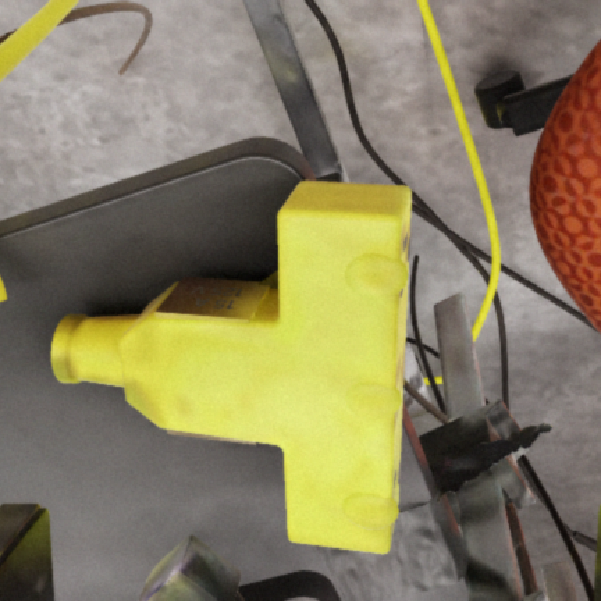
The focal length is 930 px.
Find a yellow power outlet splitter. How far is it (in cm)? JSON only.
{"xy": [297, 326], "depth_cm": 24.6}
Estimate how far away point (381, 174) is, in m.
1.074
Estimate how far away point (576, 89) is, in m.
0.545
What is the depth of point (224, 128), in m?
1.047
